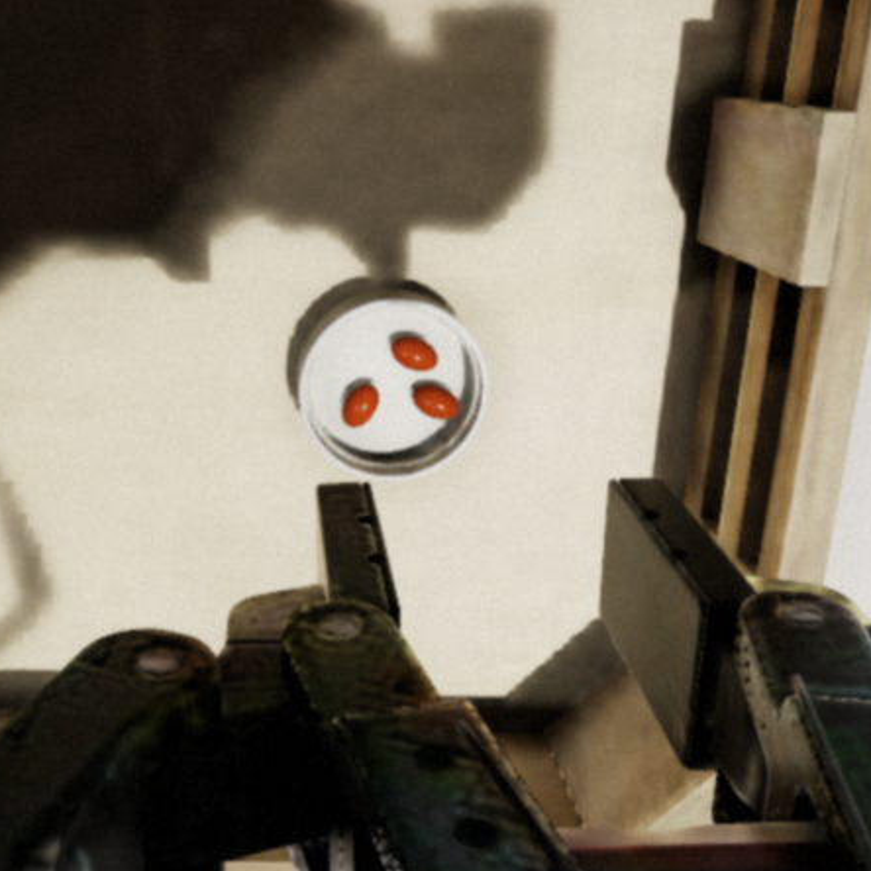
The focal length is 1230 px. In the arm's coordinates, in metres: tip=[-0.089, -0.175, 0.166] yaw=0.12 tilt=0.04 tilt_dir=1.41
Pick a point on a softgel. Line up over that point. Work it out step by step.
Softgel: at (361, 395)
Where the gripper would land: (394, 362)
Gap right in the picture ≈ -0.008 m
Gap up in the picture ≈ -0.006 m
Picture right, in the arm's axes = (cos(yaw), sin(yaw)) = (cos(0.12), sin(0.12)) = (0.993, 0.120)
Picture up, in the arm's axes = (-sin(yaw), cos(yaw)) = (-0.120, 0.993)
Move = gap right × picture right + gap up × picture up = -0.008 × (0.993, 0.120) + (-0.006) × (-0.120, 0.993) = (-0.007, -0.007) m
New position = tip + move = (-0.089, -0.175) + (-0.007, -0.007) = (-0.096, -0.182) m
Distance to move = √((-0.007)² + (-0.007)²) = 0.010 m
Lined up to begin with (within 0.02 m)? 0.010 < 0.02, so yes
